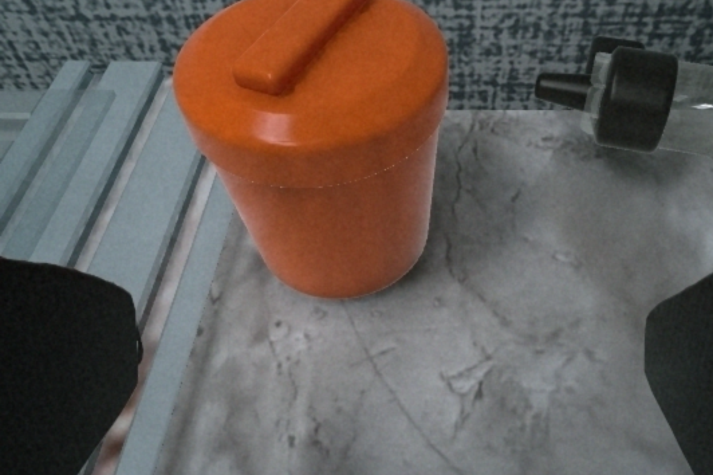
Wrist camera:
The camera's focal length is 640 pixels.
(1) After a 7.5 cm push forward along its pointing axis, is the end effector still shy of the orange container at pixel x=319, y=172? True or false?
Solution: False.
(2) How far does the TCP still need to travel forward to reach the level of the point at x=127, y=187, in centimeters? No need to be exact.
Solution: 12 cm.
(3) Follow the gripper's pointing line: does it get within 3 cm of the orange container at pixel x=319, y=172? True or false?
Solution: True.
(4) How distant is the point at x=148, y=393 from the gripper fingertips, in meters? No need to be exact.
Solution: 0.10 m.
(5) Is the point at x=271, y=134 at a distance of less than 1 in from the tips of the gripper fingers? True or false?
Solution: False.
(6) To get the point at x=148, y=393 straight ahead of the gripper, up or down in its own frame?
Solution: Down.
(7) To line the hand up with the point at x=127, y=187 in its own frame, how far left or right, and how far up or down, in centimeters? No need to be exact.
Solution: Left: 10 cm / down: 3 cm.
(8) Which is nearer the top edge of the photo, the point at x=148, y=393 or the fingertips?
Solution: The fingertips.
